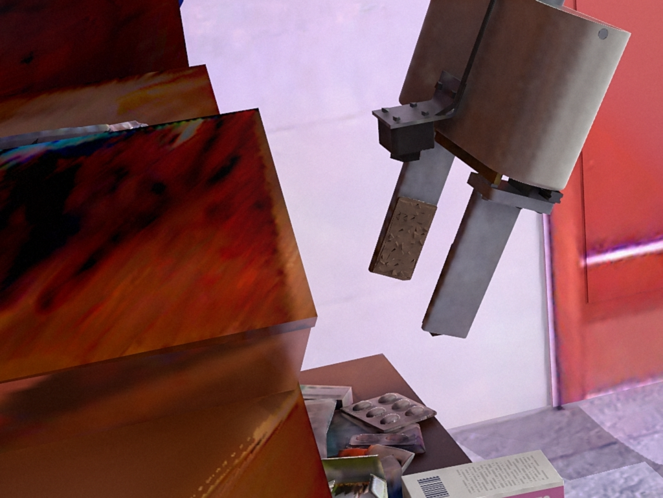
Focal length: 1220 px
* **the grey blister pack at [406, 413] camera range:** 1099 mm.
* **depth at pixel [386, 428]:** 1073 mm.
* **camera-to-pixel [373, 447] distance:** 1015 mm.
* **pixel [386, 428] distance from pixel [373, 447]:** 60 mm.
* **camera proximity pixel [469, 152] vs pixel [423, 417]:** Pixel [469, 152].
